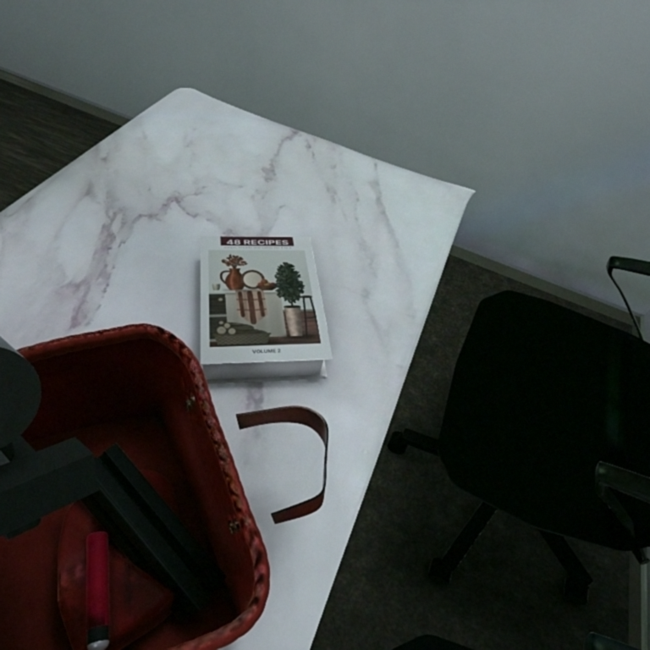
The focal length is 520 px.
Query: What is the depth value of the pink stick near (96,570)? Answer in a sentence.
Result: The depth is 420 millimeters.
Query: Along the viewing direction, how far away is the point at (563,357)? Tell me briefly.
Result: 1111 millimeters.
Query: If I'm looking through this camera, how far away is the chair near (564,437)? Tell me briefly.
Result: Depth: 983 millimeters.
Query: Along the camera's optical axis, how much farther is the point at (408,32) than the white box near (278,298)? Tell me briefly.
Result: by 837 millimeters
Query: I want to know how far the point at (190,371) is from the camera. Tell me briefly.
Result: Close to 446 millimeters.
